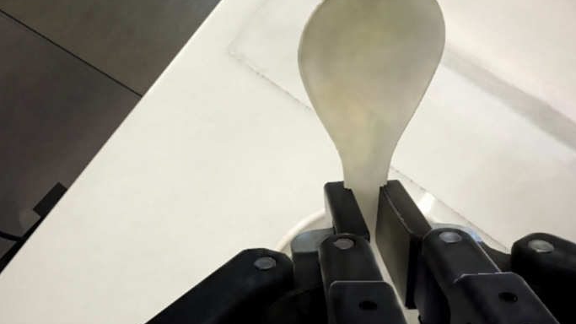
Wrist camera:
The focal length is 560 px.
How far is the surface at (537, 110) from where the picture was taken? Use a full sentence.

Looking through the camera, the surface at (537, 110) is about 35.1cm away.

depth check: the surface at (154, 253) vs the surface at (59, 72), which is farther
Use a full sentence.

Between the surface at (154, 253) and the surface at (59, 72), the one lying at greater depth is the surface at (59, 72).

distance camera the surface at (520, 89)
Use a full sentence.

Along the camera's viewing axis, the surface at (520, 89) is 35.3cm out.

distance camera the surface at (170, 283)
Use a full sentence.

From the lens, the surface at (170, 283) is about 31.5cm away.

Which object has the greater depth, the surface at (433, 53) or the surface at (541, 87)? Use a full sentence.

Comparing the surface at (541, 87) and the surface at (433, 53), the more distant object is the surface at (541, 87).

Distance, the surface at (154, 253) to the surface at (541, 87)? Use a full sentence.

The vector from the surface at (154, 253) to the surface at (541, 87) has a length of 25.5cm.

